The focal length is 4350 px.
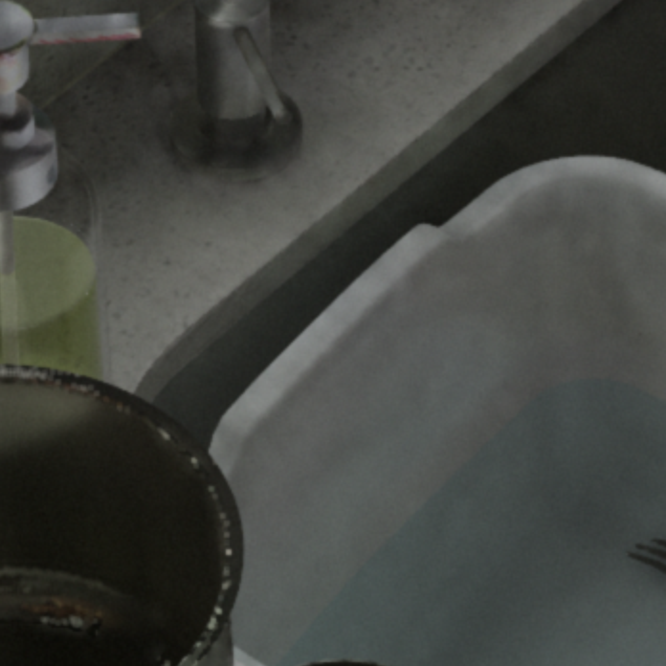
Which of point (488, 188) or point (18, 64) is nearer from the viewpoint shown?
point (18, 64)

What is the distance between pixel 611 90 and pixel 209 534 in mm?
437

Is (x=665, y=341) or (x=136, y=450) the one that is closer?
(x=136, y=450)

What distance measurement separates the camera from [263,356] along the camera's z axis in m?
1.681

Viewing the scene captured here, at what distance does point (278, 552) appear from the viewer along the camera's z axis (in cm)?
166.5

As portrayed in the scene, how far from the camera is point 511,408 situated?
5.822 feet

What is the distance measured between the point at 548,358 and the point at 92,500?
34.1 cm

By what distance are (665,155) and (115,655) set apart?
0.465 metres

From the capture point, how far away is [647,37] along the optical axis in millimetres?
1812

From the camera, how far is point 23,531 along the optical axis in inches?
59.35

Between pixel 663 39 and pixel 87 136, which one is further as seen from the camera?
pixel 663 39

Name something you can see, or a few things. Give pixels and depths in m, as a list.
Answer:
- soap dispenser pump (12, 146): 1.475 m
- metal cooking pot (6, 555): 1.517 m

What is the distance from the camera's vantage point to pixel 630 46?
71.03 inches

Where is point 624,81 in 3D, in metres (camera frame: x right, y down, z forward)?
(0.122, -0.105, 1.814)

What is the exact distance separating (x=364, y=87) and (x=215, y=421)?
0.150 m

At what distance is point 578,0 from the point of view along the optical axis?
1.752 metres

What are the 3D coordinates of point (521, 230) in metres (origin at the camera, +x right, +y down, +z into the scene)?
(0.075, -0.041, 1.725)

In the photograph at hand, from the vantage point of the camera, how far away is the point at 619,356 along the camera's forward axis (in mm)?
1782
